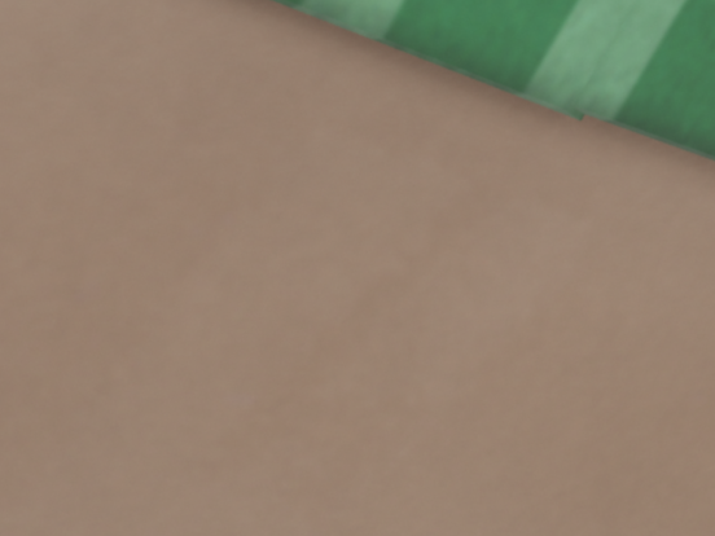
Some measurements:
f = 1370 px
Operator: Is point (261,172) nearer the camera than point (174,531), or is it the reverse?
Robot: point (261,172)
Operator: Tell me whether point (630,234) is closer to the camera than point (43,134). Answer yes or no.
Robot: no
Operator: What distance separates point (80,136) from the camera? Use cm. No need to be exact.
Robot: 18
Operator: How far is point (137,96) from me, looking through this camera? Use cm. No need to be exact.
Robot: 18
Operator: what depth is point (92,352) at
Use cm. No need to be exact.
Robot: 21
